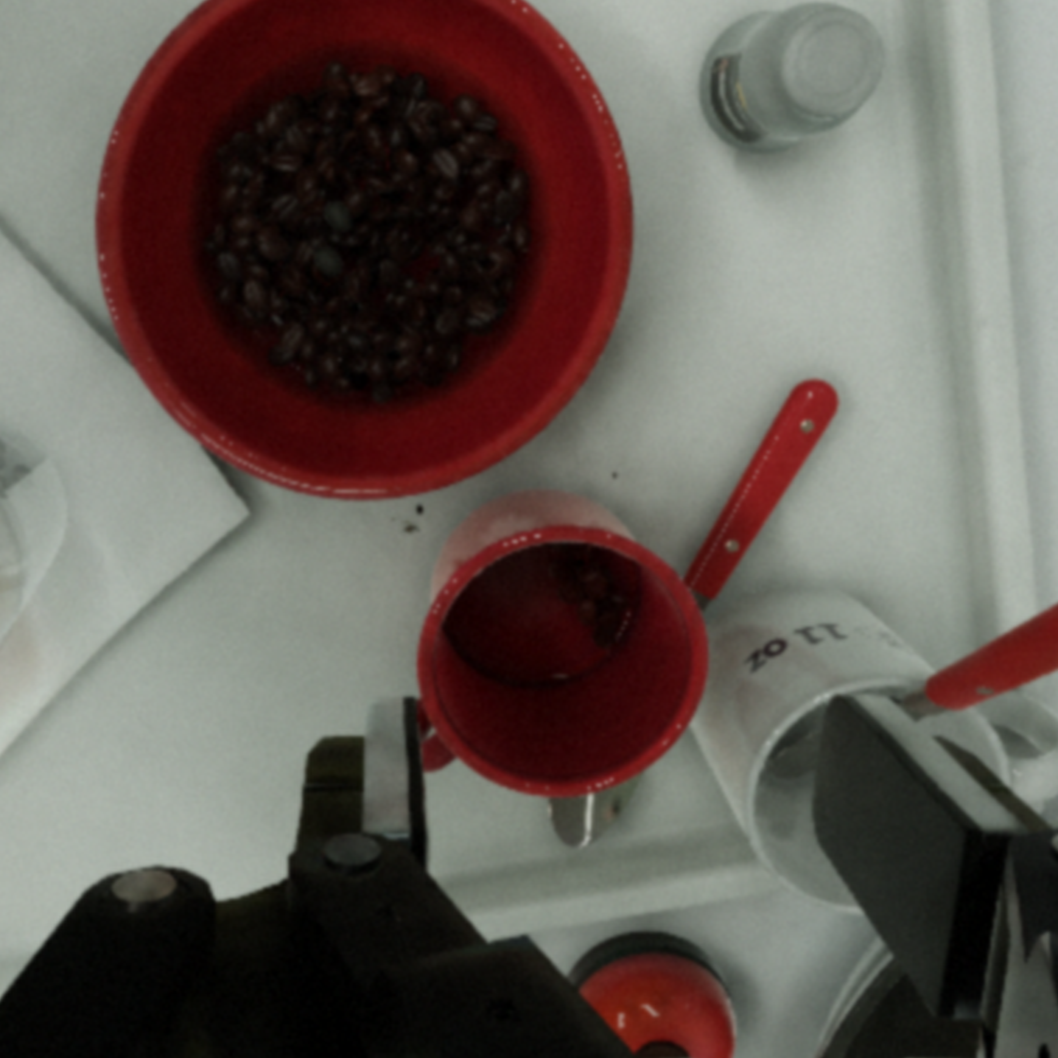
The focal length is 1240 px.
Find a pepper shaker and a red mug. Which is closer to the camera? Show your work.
Pepper shaker: pixel (782, 54), depth: about 34.9 cm
Red mug: pixel (508, 703), depth: about 45.5 cm
Compare the depths: 34.9 < 45.5
Closer: pepper shaker
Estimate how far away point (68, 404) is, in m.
0.45
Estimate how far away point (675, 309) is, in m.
0.44
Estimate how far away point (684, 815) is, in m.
0.49
